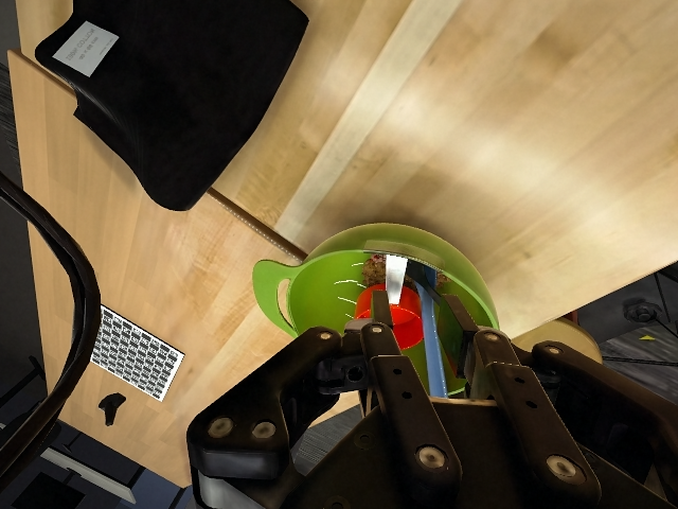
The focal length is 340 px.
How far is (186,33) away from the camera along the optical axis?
0.230 meters

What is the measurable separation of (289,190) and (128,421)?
109.0 centimetres

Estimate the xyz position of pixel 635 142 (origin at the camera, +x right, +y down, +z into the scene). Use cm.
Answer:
(20.5, -7.7, 23.3)

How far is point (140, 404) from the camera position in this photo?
91.0 centimetres

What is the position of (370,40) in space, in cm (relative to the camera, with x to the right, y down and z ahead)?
(2.3, -15.6, 24.6)

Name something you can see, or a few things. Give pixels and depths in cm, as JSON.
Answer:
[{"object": "calibration board", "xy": [149, 356], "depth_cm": 69.3}]

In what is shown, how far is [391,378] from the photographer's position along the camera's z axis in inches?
3.54

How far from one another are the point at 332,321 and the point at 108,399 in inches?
9.86

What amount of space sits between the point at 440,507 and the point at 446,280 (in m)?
0.283

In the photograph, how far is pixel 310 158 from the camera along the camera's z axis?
31.8cm

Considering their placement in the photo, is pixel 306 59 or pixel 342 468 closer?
pixel 342 468

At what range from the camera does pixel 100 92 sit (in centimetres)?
25.4

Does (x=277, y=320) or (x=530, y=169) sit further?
(x=277, y=320)

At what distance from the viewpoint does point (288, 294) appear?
311mm

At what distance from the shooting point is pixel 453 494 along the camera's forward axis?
0.207 feet

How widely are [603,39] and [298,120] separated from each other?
220 mm

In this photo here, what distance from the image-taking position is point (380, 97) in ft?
0.874

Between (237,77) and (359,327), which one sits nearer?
(359,327)
